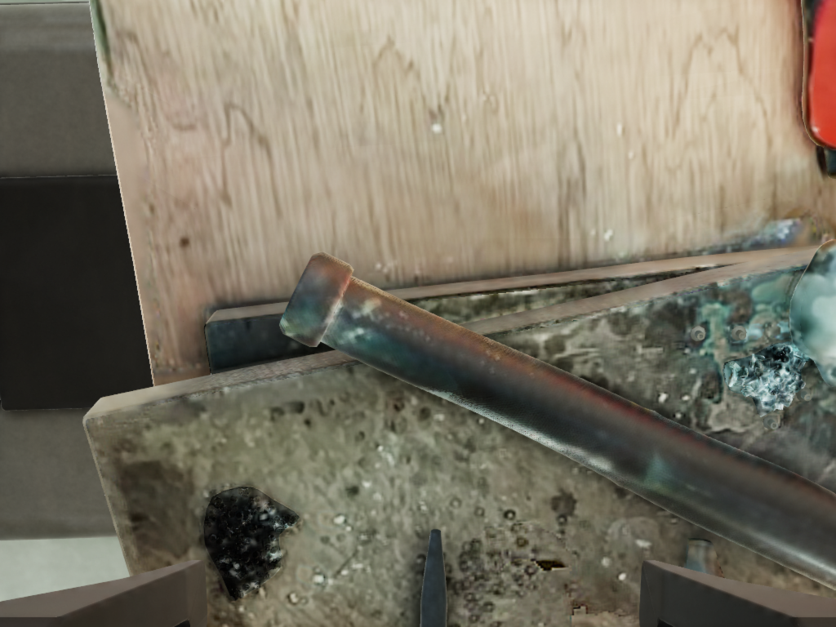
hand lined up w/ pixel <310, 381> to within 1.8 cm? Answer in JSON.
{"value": false}

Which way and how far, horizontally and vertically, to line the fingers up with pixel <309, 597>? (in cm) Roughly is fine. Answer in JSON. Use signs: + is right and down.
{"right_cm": -3, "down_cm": 5}

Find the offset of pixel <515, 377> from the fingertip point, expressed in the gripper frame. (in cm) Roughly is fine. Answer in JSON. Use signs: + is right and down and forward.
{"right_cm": 2, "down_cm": -3, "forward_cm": 7}

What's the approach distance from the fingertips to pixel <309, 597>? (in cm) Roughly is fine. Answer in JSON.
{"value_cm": 8}

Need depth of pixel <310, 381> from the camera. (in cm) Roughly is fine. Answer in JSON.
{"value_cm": 28}

